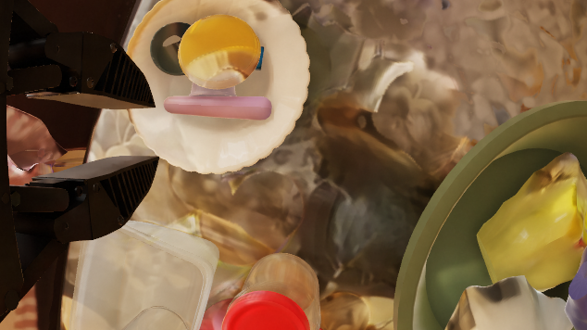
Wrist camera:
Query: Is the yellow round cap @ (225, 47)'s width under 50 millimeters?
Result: no
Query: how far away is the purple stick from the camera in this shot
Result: around 286 millimeters
